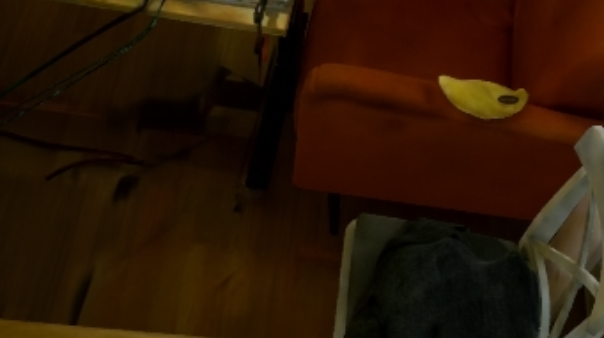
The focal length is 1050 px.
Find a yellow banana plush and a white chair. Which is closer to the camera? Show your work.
Yellow banana plush: pixel (459, 92), depth: about 233.8 cm
White chair: pixel (594, 142), depth: about 206.3 cm
Depths: 206.3 < 233.8
Closer to the camera: white chair
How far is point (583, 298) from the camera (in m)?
2.835
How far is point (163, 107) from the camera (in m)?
3.080
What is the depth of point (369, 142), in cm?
246.3
